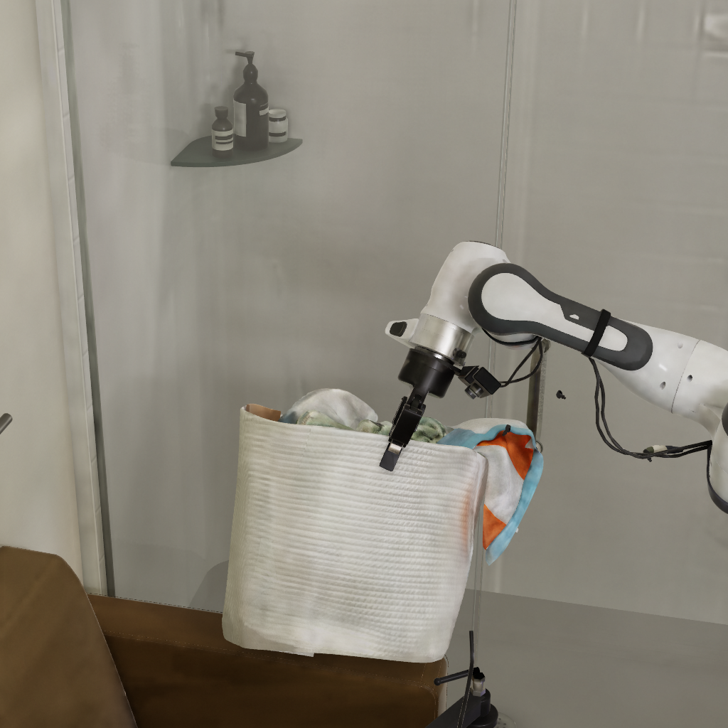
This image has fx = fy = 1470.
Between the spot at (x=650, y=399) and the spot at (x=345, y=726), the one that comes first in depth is the spot at (x=650, y=399).
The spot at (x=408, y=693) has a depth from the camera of 2.39 m.
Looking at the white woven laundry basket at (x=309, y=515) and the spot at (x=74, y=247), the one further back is the spot at (x=74, y=247).
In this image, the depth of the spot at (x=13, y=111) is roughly 2.34 m.
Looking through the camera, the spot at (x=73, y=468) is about 2.78 m away.
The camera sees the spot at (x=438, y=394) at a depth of 2.13 m.
